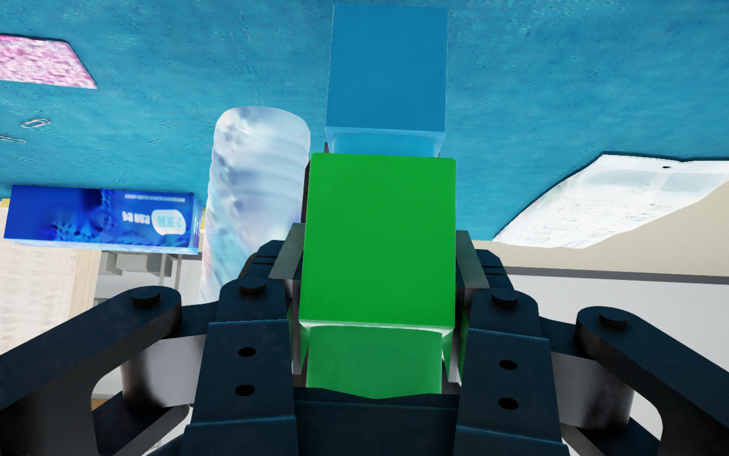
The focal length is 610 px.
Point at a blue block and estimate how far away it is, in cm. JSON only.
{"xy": [369, 84], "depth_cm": 15.8}
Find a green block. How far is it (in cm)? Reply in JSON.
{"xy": [408, 235], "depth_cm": 12.4}
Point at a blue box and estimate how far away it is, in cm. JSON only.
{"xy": [173, 227], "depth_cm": 61.3}
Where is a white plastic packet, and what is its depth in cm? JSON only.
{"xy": [631, 204], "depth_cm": 52.3}
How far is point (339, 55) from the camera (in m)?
0.159
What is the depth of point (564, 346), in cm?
10.9
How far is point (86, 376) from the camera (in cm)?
9.1
